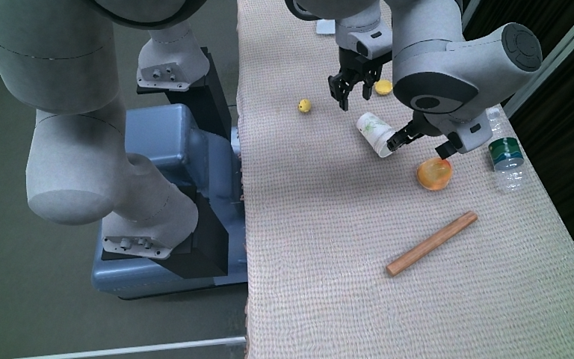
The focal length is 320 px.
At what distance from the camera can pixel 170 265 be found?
86.5 cm

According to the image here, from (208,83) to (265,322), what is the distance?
696 millimetres

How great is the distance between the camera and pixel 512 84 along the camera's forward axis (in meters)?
0.417

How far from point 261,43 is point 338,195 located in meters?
0.584

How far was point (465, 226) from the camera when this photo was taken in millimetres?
695

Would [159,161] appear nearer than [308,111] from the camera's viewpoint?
Yes

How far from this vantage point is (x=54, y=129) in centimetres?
40.4

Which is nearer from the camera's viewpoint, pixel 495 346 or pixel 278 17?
pixel 495 346

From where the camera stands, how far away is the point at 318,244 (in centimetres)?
71.8

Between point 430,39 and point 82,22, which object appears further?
point 430,39

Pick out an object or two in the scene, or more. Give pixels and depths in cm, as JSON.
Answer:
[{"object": "white cups", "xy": [371, 122], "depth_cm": 79.2}, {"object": "brown wooden stick", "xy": [407, 259], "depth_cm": 66.3}, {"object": "clear plastic bottle", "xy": [505, 153], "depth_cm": 73.4}]

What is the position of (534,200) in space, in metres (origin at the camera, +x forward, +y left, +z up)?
(0.741, -0.575, -0.048)

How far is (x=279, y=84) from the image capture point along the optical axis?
3.109ft

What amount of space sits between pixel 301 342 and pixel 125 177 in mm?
449

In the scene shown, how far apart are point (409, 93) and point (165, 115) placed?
66.3cm

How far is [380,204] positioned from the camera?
753 mm

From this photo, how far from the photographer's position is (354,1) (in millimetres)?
295

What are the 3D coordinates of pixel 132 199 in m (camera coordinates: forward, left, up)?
(0.528, 0.256, -0.033)
